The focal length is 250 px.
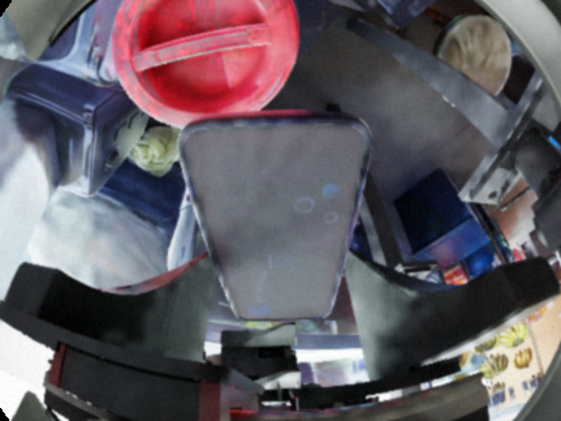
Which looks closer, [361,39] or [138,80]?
[138,80]

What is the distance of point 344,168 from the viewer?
0.099 m

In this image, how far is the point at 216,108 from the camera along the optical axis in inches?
8.45

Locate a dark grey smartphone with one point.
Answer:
[300,217]

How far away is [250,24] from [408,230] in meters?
1.536

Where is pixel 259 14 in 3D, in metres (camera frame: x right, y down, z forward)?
(-0.022, -0.167, 0.166)

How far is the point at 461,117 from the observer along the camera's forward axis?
3.532 feet

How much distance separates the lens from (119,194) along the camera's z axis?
492 mm

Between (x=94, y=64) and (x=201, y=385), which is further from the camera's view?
(x=94, y=64)

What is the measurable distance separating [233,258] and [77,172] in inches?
13.13

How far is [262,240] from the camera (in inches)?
5.01

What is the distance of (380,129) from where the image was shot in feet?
3.852

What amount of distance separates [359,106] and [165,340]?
121.2 centimetres

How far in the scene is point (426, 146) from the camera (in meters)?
1.250

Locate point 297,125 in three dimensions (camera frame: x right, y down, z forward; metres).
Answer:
(0.006, -0.031, 0.087)

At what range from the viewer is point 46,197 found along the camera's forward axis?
0.249m

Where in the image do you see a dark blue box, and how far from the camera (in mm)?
(437, 213), 1273 mm

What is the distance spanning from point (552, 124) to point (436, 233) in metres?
1.250

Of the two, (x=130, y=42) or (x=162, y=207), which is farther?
(x=162, y=207)
